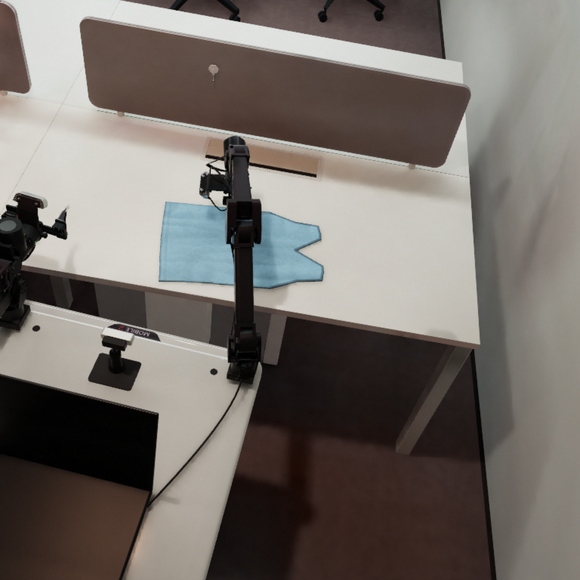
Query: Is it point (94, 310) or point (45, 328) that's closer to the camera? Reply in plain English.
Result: It looks like point (45, 328) is nearer.
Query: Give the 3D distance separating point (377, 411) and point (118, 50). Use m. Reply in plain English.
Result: I'd say 1.55 m.
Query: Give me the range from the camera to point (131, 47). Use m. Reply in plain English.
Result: Roughly 2.09 m.
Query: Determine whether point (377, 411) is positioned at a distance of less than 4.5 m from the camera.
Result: yes
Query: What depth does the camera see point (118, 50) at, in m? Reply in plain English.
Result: Its depth is about 2.11 m.
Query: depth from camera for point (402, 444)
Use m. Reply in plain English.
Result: It's roughly 2.43 m from the lens.
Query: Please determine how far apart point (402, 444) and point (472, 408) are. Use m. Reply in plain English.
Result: I get 0.38 m.
